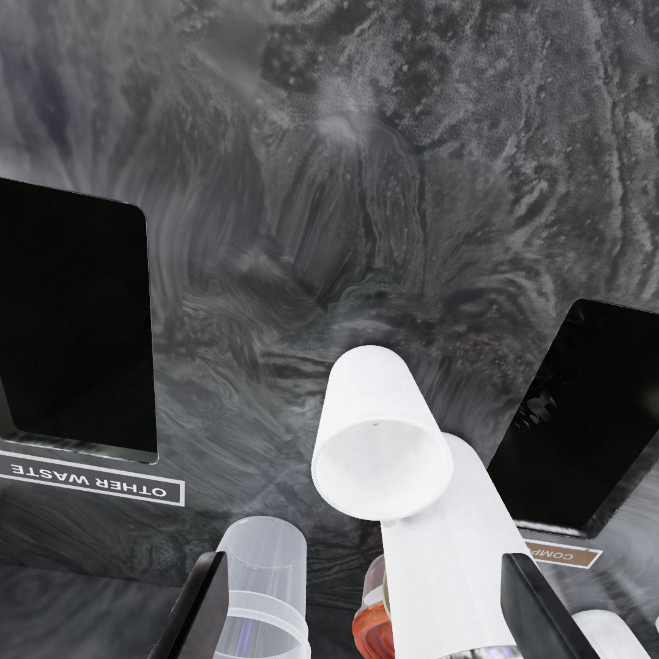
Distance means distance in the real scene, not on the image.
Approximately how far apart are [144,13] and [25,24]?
2.59 inches

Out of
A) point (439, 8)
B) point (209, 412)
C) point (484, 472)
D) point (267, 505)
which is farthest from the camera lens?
point (267, 505)

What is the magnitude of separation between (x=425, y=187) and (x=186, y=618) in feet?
0.670

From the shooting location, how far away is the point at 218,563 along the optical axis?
0.275 ft

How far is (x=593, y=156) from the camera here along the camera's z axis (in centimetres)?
14.3

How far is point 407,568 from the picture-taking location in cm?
15.9

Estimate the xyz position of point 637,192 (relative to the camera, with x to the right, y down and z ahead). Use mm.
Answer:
(192, -86, 149)

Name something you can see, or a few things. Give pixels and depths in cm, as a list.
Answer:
- white mug [393, 440]: 19.1 cm

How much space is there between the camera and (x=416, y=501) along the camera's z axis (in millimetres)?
149

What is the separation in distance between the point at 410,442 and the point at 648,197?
21.5cm

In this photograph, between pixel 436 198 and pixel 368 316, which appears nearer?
pixel 436 198

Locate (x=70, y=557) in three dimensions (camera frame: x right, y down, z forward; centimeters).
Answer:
(-28.9, 25.4, 33.3)

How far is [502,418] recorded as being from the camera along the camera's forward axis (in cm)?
22.2

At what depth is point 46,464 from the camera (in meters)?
0.274

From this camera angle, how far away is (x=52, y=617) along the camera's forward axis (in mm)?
313

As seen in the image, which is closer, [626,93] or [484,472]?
[626,93]

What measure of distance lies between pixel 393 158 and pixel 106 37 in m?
0.169

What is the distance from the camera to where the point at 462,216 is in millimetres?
162
